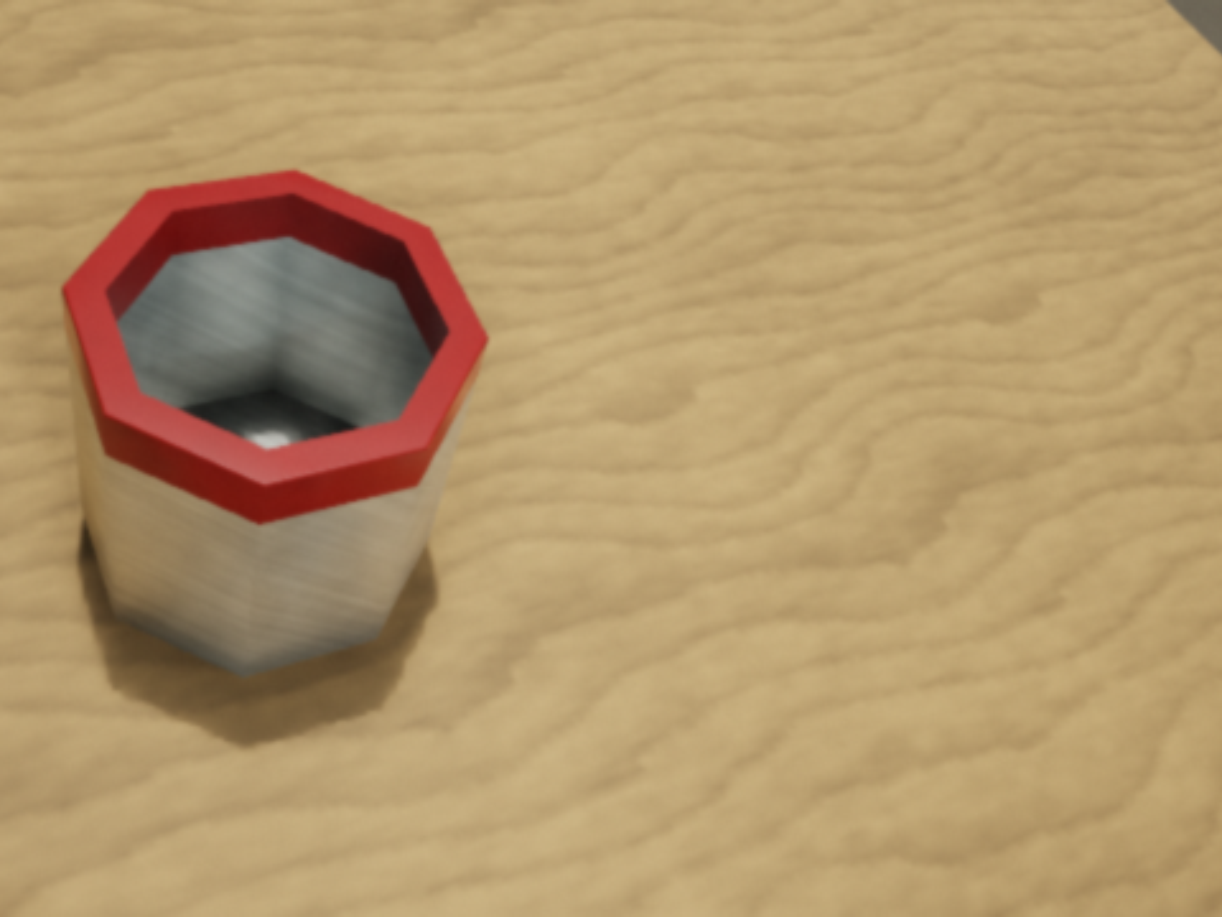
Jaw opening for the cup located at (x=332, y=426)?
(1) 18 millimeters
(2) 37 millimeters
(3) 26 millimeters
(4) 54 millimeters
2

